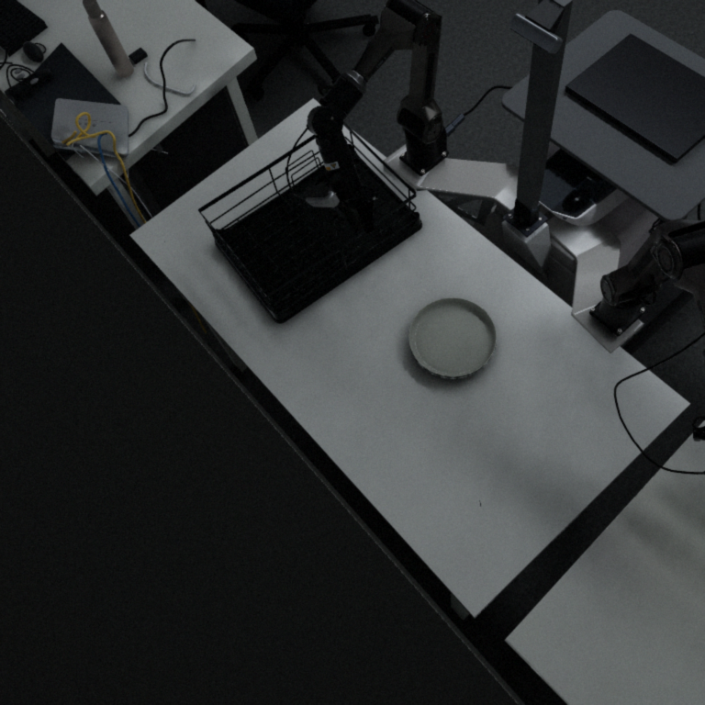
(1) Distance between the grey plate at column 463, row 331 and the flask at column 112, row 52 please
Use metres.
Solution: 1.23 m.
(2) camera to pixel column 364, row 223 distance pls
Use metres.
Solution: 1.43 m.
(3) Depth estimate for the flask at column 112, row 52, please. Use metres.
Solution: 1.90 m.
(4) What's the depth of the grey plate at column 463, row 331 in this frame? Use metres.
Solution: 1.52 m.
